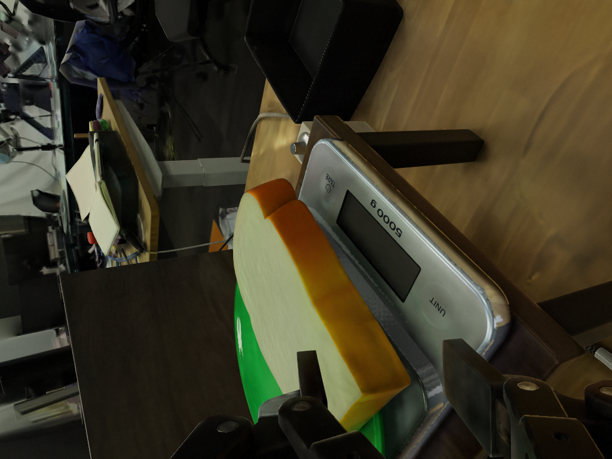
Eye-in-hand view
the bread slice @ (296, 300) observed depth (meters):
0.210
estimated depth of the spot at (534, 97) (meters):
0.319
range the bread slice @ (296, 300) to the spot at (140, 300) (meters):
0.436
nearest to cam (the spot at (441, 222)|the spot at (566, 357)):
spot at (566, 357)
